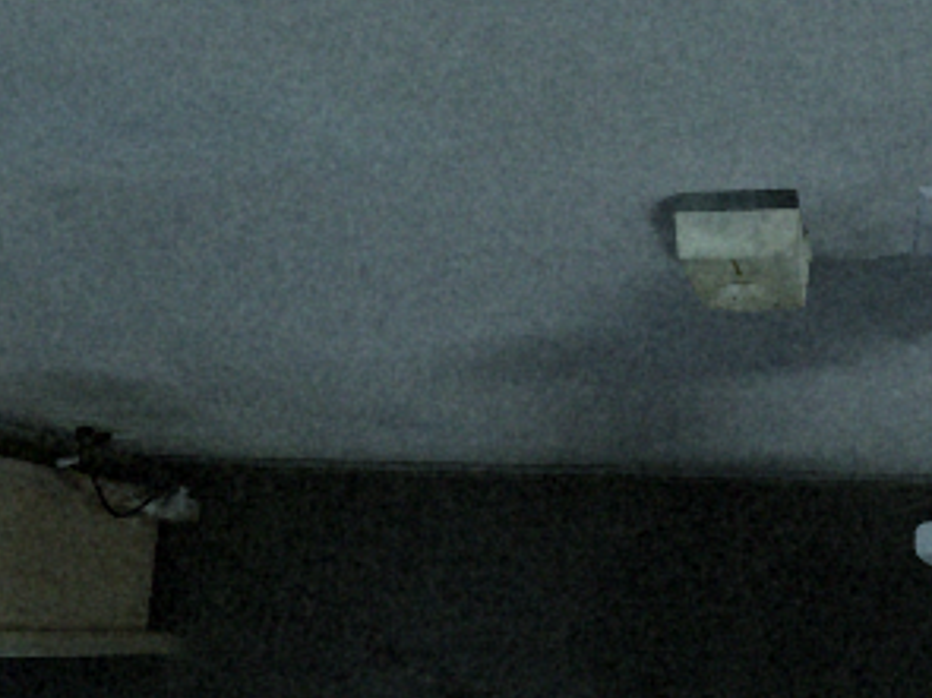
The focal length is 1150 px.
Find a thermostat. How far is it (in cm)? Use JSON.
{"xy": [731, 251], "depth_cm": 68.5}
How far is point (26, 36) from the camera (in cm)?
55.6
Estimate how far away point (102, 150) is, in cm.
69.0
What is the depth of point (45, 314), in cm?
109.5
